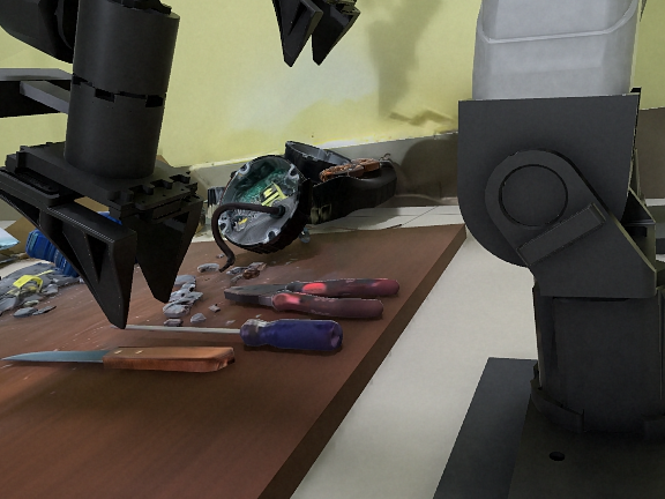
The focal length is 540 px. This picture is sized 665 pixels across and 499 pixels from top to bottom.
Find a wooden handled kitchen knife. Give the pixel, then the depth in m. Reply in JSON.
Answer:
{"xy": [208, 354], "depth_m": 0.395}

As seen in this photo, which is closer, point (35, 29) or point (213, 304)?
point (35, 29)

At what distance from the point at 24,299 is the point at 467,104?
64.1 cm

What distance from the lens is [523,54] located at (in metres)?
0.20

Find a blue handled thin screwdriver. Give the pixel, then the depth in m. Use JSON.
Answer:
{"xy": [273, 330], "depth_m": 0.402}

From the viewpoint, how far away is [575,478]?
203mm

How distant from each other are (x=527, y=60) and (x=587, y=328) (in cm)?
10.8

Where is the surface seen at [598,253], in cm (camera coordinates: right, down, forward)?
(9.7, 0.1, 19.6)

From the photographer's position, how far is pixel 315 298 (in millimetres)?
461

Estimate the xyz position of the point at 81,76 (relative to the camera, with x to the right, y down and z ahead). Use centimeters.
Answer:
(-14.9, -10.2, 31.9)

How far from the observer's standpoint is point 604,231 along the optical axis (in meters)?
0.19

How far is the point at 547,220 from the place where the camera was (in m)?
0.20

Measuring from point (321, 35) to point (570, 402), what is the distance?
2.016ft

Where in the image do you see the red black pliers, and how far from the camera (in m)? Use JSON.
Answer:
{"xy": [316, 293], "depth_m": 0.500}

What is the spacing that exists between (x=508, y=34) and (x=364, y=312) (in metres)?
0.27

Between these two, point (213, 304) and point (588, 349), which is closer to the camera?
point (588, 349)

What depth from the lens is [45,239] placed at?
78.9 centimetres

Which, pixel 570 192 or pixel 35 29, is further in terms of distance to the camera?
pixel 35 29

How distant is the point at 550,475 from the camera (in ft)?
0.68

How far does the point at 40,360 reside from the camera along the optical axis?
0.46 meters
